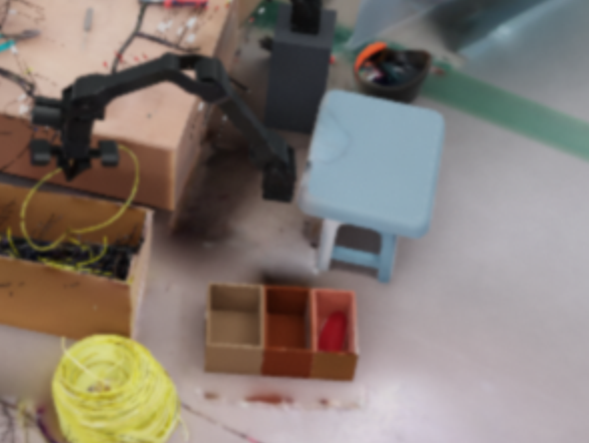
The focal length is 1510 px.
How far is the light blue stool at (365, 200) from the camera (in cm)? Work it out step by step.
Physical span ≈ 40.4 cm
Edge pixels: (352, 262), (387, 100)
Span in the image = √((387 - 352)² + (262 - 100)²) = 166 px
Depth = focal length × physical span / span in the image = 1510 × 40.4 / 166 = 367.5 cm
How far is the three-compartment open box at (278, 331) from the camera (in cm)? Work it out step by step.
Physical span ≈ 33.4 cm
Edge pixels: (204, 327), (356, 336)
Span in the image = √((356 - 204)² + (336 - 327)²) = 152 px
Depth = focal length × physical span / span in the image = 1510 × 33.4 / 152 = 331.8 cm
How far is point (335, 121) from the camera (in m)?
3.509
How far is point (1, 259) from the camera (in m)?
3.172
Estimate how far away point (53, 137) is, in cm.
334.5
